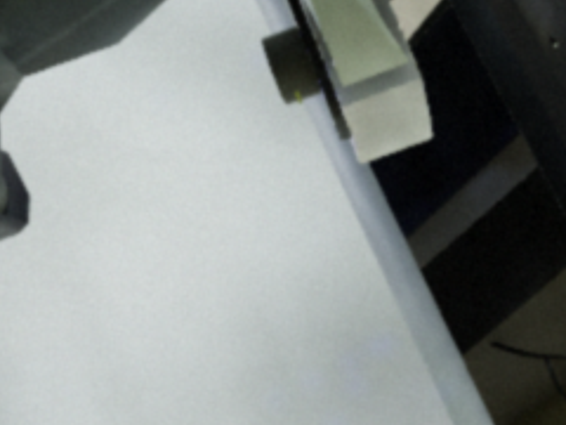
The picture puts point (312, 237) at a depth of sixty-two centimetres.
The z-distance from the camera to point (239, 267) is fifty-nine centimetres.
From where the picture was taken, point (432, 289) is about one hundred twenty-one centimetres away.
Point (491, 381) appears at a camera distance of one hundred thirty-three centimetres.
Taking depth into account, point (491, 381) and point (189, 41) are seventy-six centimetres apart.
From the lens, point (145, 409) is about fifty-three centimetres away.
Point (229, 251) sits fifty-nine centimetres from the camera.
